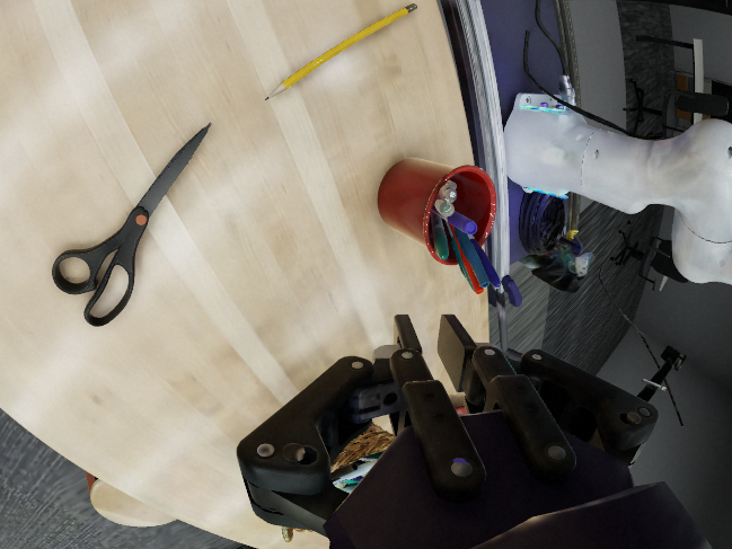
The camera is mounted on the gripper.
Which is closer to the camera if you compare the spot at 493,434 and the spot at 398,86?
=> the spot at 493,434
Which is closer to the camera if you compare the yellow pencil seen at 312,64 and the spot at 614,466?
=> the spot at 614,466
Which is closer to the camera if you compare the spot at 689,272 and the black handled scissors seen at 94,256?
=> the black handled scissors seen at 94,256
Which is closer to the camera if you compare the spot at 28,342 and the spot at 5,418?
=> the spot at 28,342
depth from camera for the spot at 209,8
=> approximately 18.1 centimetres
